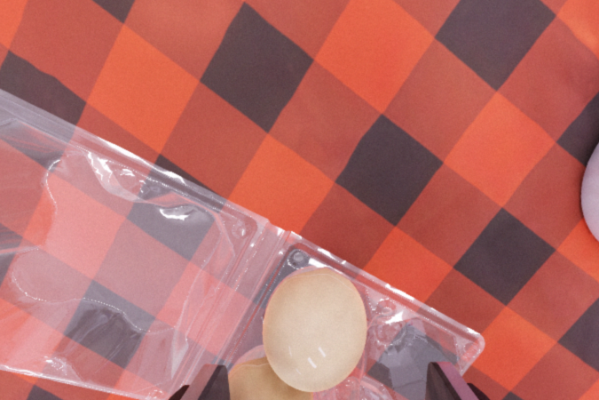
Figure out the distance from the fingertips to the spot at x=591, y=29. Use inches. -> 7.7 in.
